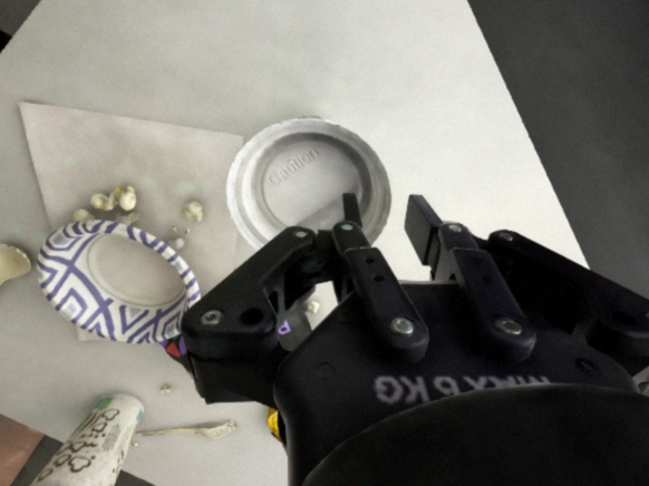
Q1. What's the gripper-frame vertical offset between the gripper's line and the white blue patterned bowl near (94, 282)?
[A] 14.1 centimeters down
[B] 14.1 centimeters up
A1. [A] 14.1 centimeters down

Q2. Quick check: fingertips to the white blue patterned bowl near (94, 282), along the approach axis, how far?
[A] 12.5 centimeters
[B] 6.6 centimeters
A2. [A] 12.5 centimeters

Q3. The cream spoon near (3, 269): how do the jaws need to move on all three axes to get there?
[A] 37.0 centimeters to the right; 12.2 centimeters down; 12.6 centimeters forward
[B] 37.0 centimeters to the left; 12.2 centimeters down; 12.6 centimeters forward
[C] 37.0 centimeters to the right; 12.2 centimeters up; 12.6 centimeters forward
[D] 37.0 centimeters to the left; 12.2 centimeters up; 12.6 centimeters forward
A3. [B] 37.0 centimeters to the left; 12.2 centimeters down; 12.6 centimeters forward

